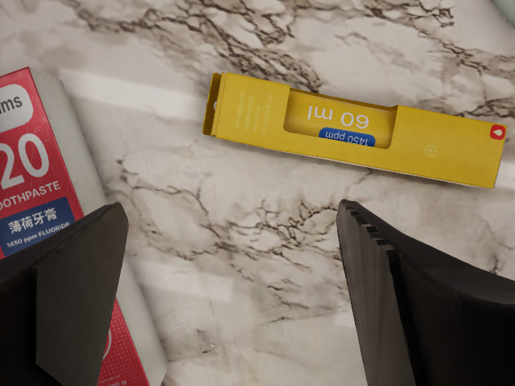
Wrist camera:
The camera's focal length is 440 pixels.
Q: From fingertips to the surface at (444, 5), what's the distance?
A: Around 21.3 cm.
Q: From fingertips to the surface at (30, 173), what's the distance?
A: Around 14.8 cm.
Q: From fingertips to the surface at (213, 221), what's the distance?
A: Around 13.9 cm.
